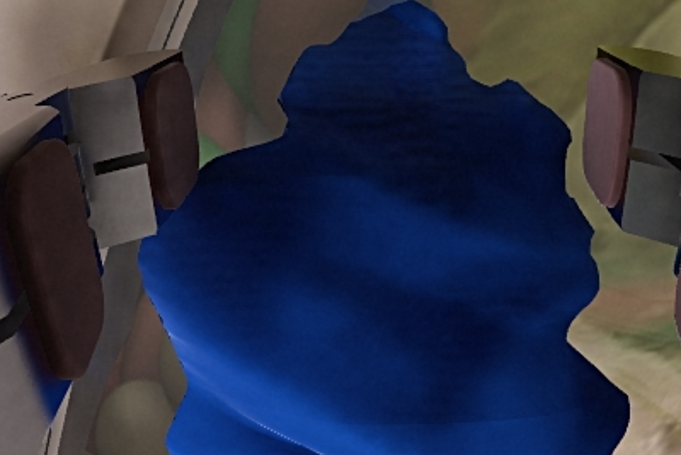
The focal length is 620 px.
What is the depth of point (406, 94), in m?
0.153
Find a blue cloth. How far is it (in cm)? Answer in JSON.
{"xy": [380, 309], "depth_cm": 13.7}
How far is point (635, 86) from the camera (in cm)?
10.4
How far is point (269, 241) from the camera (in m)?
0.140
